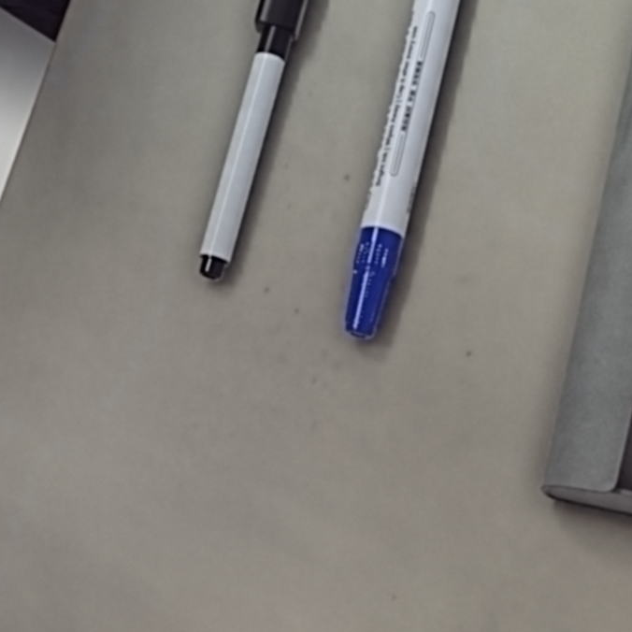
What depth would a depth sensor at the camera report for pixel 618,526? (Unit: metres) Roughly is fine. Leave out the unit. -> 0.47
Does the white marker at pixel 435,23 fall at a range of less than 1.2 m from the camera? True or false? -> true
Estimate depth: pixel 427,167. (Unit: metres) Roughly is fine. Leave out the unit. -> 0.50
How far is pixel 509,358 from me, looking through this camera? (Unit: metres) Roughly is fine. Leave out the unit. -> 0.49
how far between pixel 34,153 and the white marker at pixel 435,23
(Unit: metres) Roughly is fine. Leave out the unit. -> 0.13
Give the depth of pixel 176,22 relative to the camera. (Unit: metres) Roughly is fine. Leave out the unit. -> 0.52
